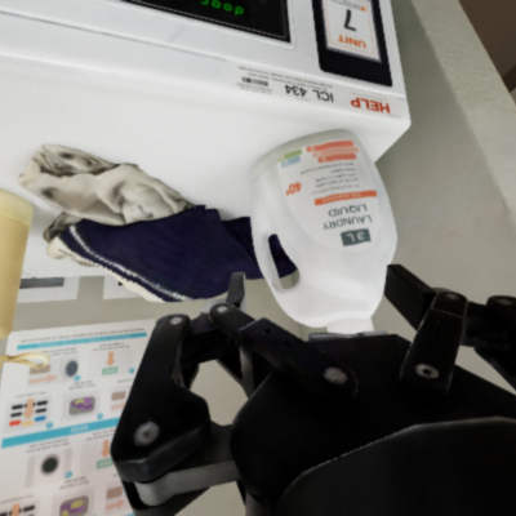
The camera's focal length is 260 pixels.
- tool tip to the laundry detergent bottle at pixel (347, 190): 18.3 centimeters
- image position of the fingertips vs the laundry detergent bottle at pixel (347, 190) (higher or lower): Lower
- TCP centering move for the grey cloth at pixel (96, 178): Left by 24.1 centimeters, then up by 4.2 centimeters
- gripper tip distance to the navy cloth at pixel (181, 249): 32.2 centimeters
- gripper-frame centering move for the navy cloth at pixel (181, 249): Left by 16.6 centimeters, then down by 7.9 centimeters
